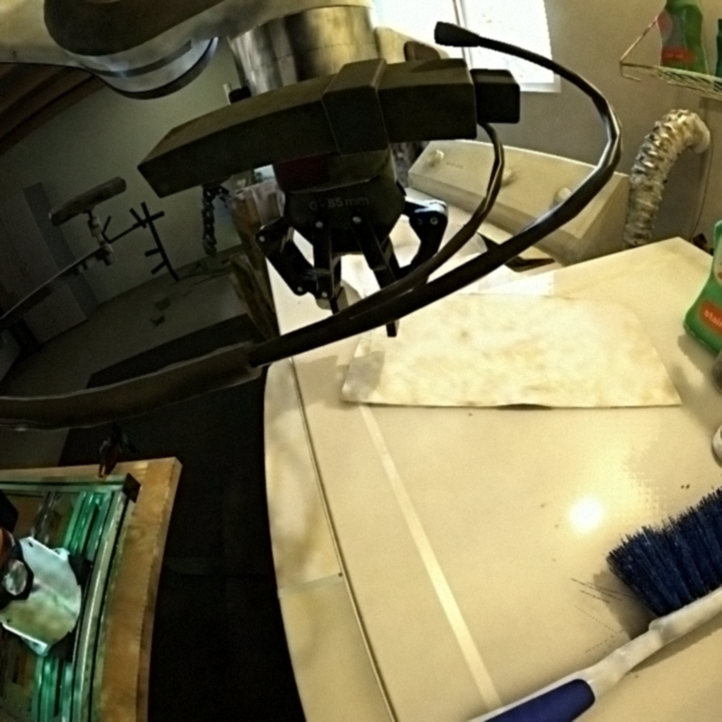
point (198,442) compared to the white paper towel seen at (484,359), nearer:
white paper towel seen at (484,359)
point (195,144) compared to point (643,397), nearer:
point (195,144)
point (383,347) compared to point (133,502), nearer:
point (383,347)
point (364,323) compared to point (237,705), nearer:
point (364,323)
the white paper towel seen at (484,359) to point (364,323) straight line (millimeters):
226
